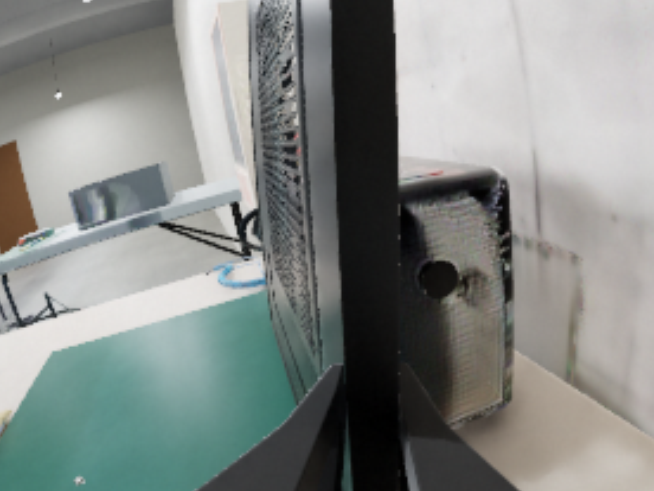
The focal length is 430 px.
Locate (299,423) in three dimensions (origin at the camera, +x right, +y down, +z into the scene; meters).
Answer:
(-0.005, 0.032, 0.073)

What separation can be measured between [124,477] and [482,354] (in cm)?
23.2

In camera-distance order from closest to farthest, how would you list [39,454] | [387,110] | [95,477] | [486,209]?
1. [387,110]
2. [486,209]
3. [95,477]
4. [39,454]

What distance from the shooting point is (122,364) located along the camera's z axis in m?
0.385

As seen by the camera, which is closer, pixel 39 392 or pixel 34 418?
pixel 34 418

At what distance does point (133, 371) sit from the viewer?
367 mm

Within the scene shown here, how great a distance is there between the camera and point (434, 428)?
6.8 centimetres

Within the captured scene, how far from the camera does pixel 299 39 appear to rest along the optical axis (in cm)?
13.0

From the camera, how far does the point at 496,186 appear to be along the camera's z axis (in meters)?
0.185

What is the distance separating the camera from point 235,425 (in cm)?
26.9

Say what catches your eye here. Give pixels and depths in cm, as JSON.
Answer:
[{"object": "grey rectangular box", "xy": [148, 181], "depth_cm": 160.0}]

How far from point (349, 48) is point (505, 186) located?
154 mm

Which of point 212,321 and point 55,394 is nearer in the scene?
point 55,394

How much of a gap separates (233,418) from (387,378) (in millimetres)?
239

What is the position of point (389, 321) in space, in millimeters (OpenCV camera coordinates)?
(10, 12, 69)

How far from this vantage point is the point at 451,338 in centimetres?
19.8

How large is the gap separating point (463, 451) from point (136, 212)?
174.8 cm

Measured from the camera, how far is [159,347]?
16.02 inches
